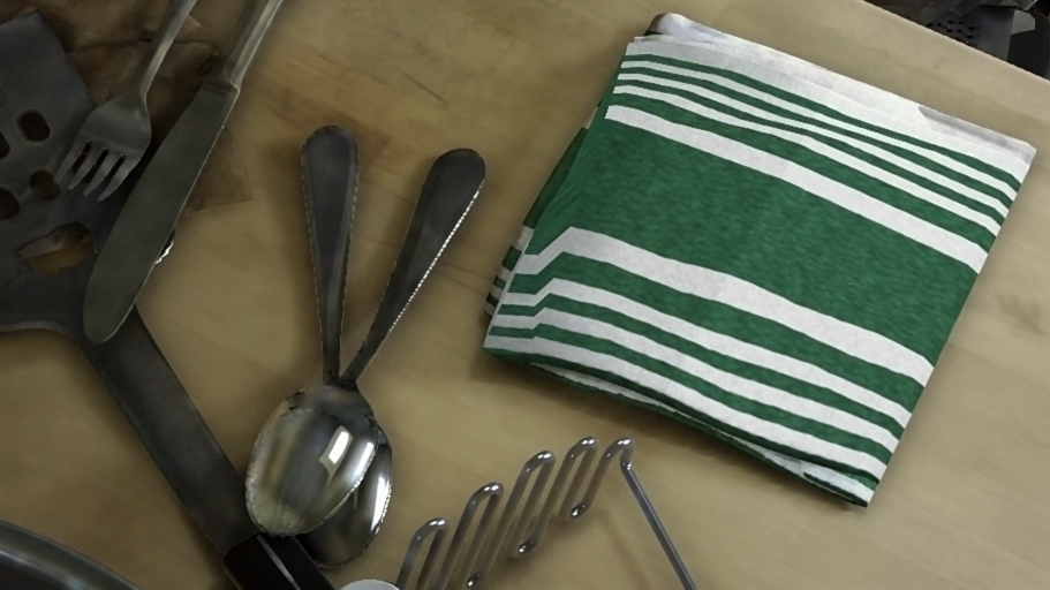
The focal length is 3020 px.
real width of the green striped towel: 165 millimeters.
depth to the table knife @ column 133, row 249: 1130 millimeters.
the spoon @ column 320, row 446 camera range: 1054 millimeters.
